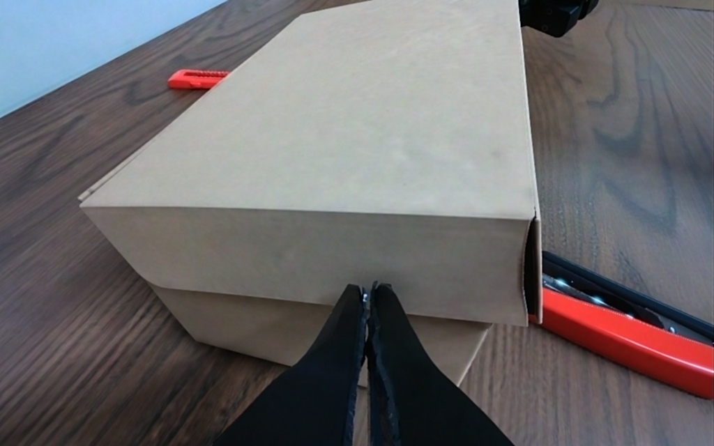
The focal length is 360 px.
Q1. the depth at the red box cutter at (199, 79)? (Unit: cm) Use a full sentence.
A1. Seen from the camera, the red box cutter at (199, 79) lies at a depth of 37.4 cm.

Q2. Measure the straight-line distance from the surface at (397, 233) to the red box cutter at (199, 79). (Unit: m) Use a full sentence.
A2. The vector from the surface at (397, 233) to the red box cutter at (199, 79) has a length of 0.371 m.

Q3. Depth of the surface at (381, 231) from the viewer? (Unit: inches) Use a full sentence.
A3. Looking through the camera, the surface at (381, 231) is about 3.3 in away.

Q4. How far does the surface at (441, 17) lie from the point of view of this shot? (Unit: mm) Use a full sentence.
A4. In this image, the depth of the surface at (441, 17) is roughly 173 mm.

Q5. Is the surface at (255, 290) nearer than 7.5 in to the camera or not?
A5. Yes.

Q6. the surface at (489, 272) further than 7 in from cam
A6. No.

